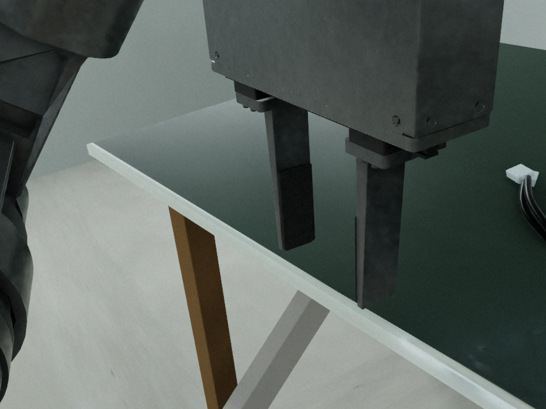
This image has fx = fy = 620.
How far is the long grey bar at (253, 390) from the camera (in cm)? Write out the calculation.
True size ≈ 5.1 cm
Edges: (239, 381), (272, 402)
Size in the image = √((272 − 239)² + (402 − 381)²) = 39 px
Distance = focal length × true size / size in the image = 620 × 5.1 / 39 = 81.1 cm
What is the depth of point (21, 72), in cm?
24.6
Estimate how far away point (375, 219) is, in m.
0.298
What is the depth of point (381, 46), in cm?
23.1
